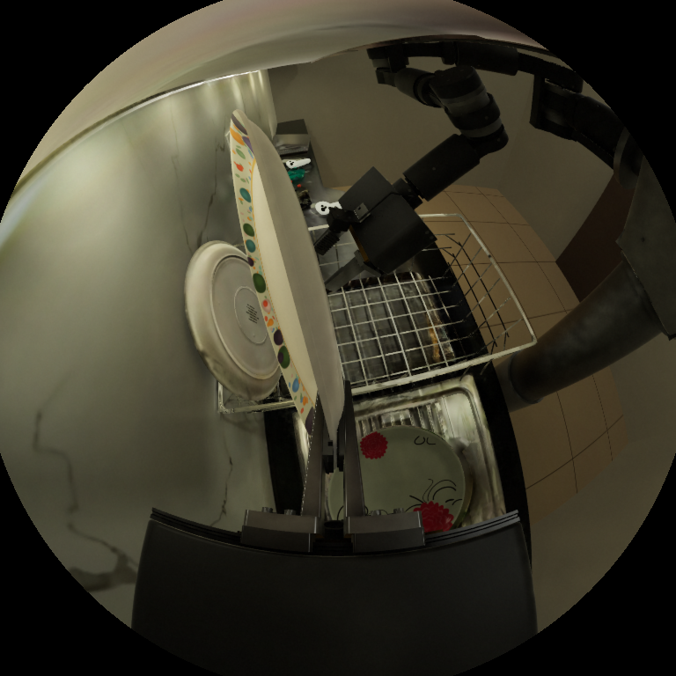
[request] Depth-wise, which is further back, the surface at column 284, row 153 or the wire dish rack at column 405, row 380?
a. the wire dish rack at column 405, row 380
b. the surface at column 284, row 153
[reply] b. the surface at column 284, row 153
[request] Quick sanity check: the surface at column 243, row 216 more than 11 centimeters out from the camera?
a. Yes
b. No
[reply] a. Yes
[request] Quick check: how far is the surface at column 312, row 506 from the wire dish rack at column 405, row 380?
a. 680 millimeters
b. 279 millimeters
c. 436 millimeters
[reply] b. 279 millimeters
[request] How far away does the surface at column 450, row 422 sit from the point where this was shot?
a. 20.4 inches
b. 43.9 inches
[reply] a. 20.4 inches
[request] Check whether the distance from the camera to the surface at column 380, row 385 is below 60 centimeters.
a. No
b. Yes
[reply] b. Yes
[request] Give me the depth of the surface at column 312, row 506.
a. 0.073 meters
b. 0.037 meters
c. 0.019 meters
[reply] a. 0.073 meters
